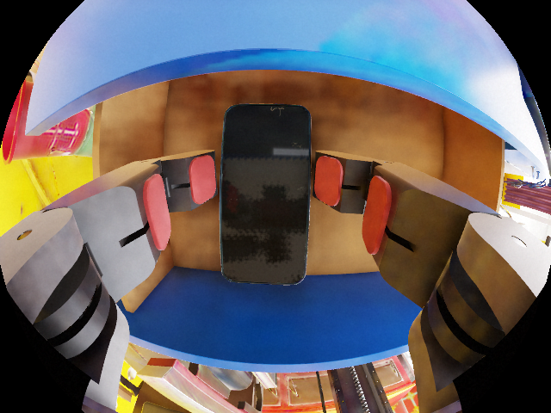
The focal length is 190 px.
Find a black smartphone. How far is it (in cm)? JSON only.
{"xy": [267, 208], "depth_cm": 16.5}
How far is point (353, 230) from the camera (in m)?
0.219
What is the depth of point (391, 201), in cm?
6.6
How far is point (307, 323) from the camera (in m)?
0.150
